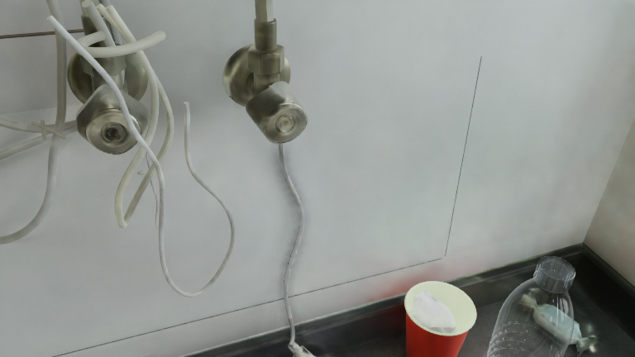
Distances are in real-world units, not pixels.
Please give distance of point column 277, row 303 from point column 178, row 214. A rough figure will do. Don't use digits. Seventeen centimetres
What's the depth to point column 409, row 235? A rough figure will do. Don't use digits. Fifty-eight centimetres
the depth at point column 403, row 341? A rough figure will do. Don't use digits. Sixty-four centimetres
Estimate the true distance between point column 253, row 88 and point column 510, row 172. A rough figure will do. Don't use digits. Thirty-three centimetres
At what distance from the camera does point column 178, row 214 appear? A rough figure will do. Don't use digits. Forty-six centimetres
Tell me if point column 253, row 88 is beyond 16 centimetres from the camera. Yes
how far away is point column 546, row 25 from the camera in this shot
A rough figure will do. Don't use digits. Forty-nine centimetres
Roughly how far is point column 403, row 341 from point column 546, row 25 in the actual scene? A rough figure will do. Don't use digits. Thirty-eight centimetres
